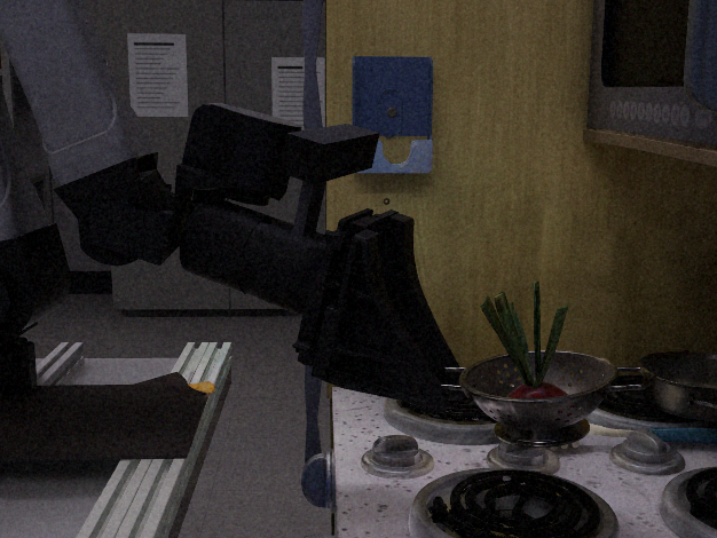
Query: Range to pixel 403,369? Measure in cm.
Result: approx. 56.1 centimeters
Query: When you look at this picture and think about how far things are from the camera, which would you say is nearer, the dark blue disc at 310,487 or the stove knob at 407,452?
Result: the stove knob
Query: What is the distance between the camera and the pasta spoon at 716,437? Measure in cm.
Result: approx. 69.3 centimeters
